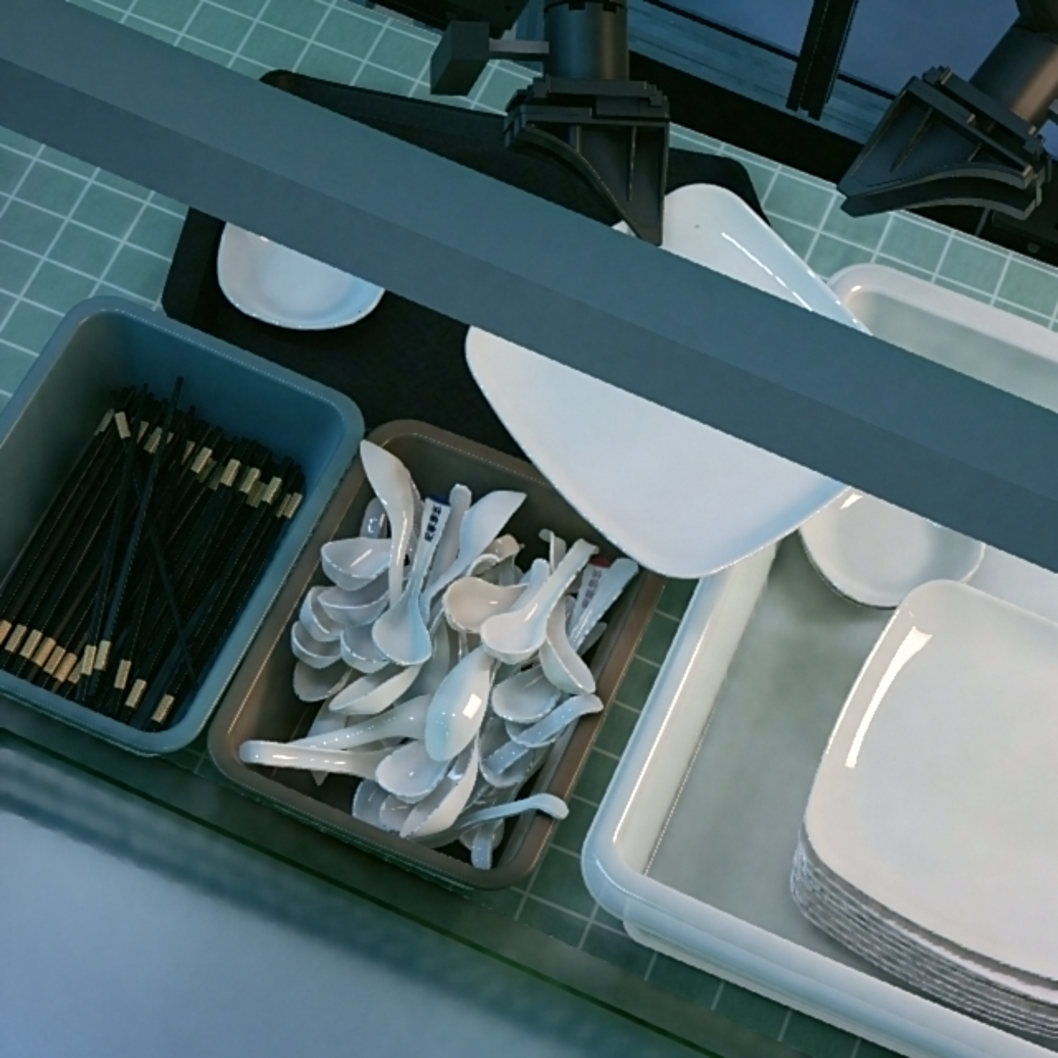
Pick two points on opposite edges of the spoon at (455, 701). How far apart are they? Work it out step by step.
True span ≈ 3.5 cm
Endpoints: (435, 692), (484, 714)
Span in the image = √((484 − 435)² + (714 − 692)²) = 54 px
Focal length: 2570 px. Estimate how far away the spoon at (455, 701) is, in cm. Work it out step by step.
Distance = focal length × true span / span in the image = 2570 × 3.5 / 54 = 166.6 cm
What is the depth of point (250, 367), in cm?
179.2
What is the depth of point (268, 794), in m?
1.636
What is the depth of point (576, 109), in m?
1.671
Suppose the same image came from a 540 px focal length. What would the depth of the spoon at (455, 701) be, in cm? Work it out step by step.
Distance = focal length × true span / span in the image = 540 × 3.5 / 54 = 35.0 cm
